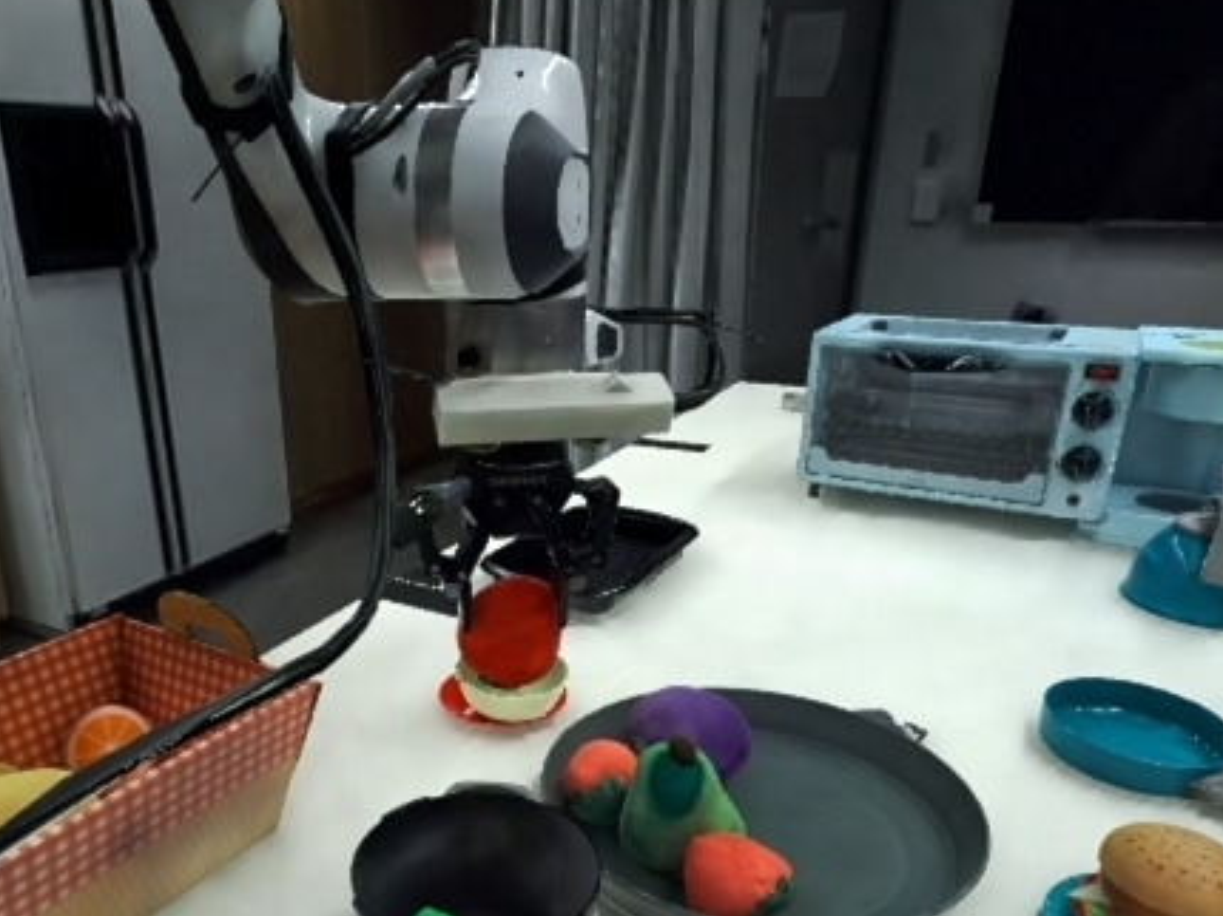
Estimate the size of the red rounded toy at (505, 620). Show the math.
Physical size ~ 7.4 cm
Endpoints: (493, 583), (527, 685)
Apparent size = sqrt((527 - 493)**2 + (685 - 583)**2) = 108 px
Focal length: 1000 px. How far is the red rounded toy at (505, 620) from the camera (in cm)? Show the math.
Depth = focal length * physical size / apparent size = 1000 * 7.4 / 108 = 68.5 cm
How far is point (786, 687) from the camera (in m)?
0.776
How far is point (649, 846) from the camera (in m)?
0.537
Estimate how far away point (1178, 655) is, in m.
0.820
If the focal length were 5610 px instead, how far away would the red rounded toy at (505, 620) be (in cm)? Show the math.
Depth = focal length * physical size / apparent size = 5610 * 7.4 / 108 = 384.4 cm
